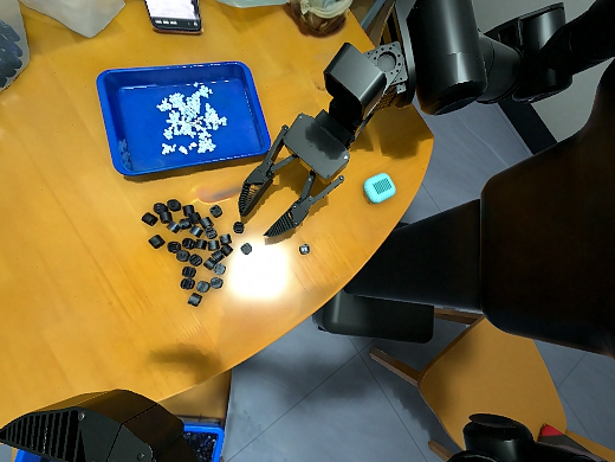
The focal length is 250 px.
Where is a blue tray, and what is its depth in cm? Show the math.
Pixel: (138, 109)
Opposite edges: (105, 125), (258, 100)
Apparent size = √((258 - 105)² + (125 - 100)²) = 155 px
Real size ≈ 21.5 cm
Distance = focal length · real size / apparent size = 250 · 21.5 / 155 = 34.7 cm
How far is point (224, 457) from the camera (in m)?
0.945
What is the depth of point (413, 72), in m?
0.287
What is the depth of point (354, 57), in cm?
19.8
